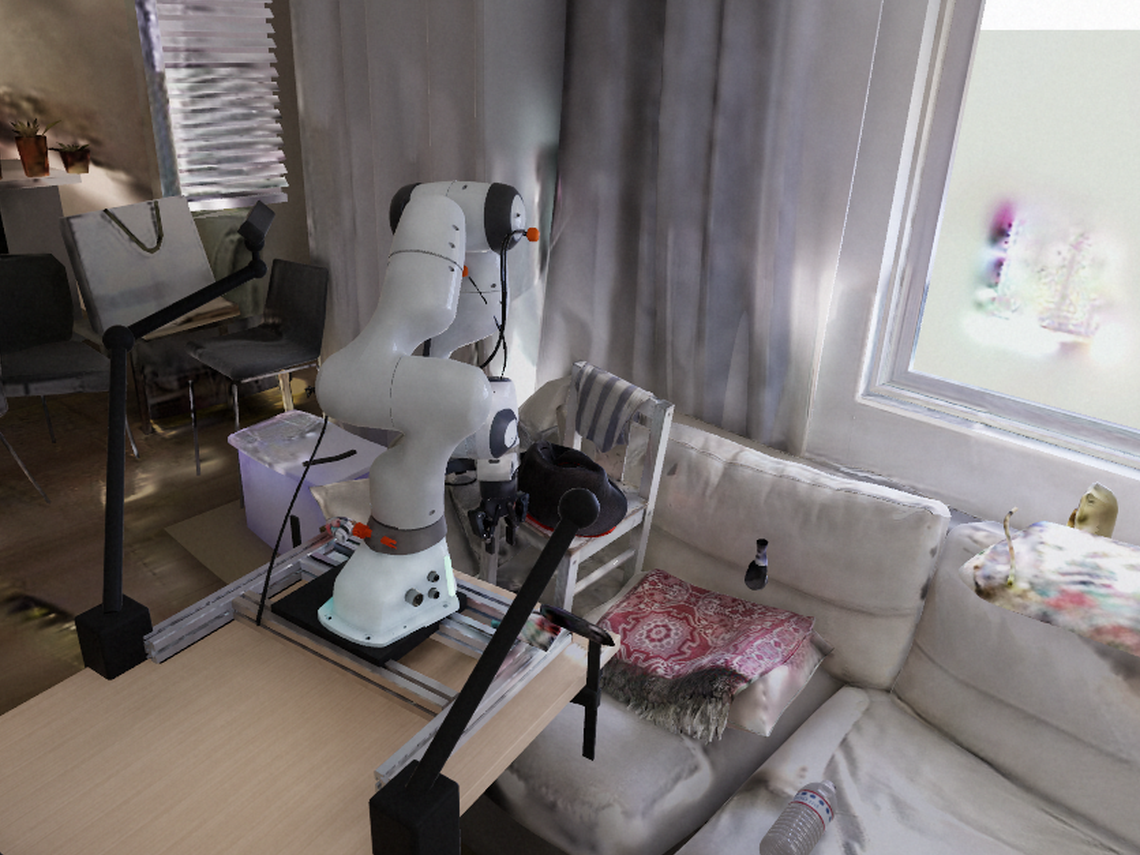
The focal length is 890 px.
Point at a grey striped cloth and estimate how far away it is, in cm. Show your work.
Location: (602, 402)
Edge pixels: (593, 443), (623, 380)
Apparent size = sqrt((623 - 593)^2 + (443 - 380)^2) = 70 px
Real size ≈ 16.0 cm
Depth = focal length * real size / apparent size = 890 * 16.0 / 70 = 203.4 cm
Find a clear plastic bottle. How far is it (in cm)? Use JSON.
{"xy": [779, 839], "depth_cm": 137.5}
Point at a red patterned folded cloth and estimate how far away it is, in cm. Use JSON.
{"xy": [685, 648], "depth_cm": 175.6}
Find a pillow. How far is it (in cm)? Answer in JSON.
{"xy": [768, 705], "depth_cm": 155.9}
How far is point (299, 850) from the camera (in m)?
1.009
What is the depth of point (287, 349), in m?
3.239
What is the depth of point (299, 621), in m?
1.324
